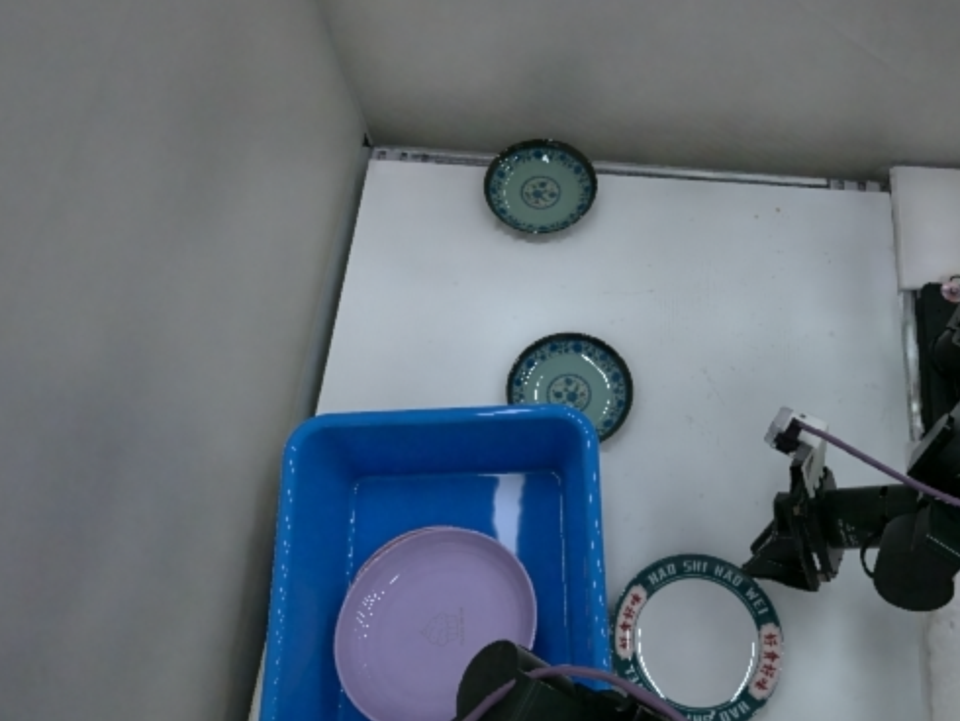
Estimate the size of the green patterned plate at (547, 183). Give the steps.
Real size ≈ 15.0 cm
Edges: (484, 186), (597, 186)
Apparent size = 597 - 484 = 113 px
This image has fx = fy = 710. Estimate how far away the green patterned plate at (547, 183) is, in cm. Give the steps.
Depth = focal length · real size / apparent size = 710 · 15.0 / 113 = 94.2 cm
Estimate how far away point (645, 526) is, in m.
0.80
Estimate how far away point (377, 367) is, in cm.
86.9
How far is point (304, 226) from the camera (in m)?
0.84
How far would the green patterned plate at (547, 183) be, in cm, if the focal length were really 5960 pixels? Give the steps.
Depth = focal length · real size / apparent size = 5960 · 15.0 / 113 = 791.2 cm
